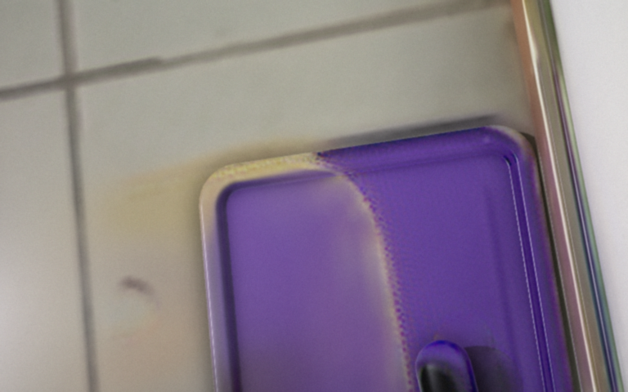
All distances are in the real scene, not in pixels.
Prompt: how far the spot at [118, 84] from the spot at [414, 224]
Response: 16.4 centimeters

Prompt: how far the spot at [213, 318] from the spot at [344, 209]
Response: 7.7 centimeters

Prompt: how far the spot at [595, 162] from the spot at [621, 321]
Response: 5.5 centimeters

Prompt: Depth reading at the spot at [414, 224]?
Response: 42.6 centimeters

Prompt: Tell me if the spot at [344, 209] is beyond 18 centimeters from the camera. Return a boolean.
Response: True

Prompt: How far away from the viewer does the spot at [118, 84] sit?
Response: 47.2 centimeters

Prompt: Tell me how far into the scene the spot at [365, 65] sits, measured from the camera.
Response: 45.2 centimeters

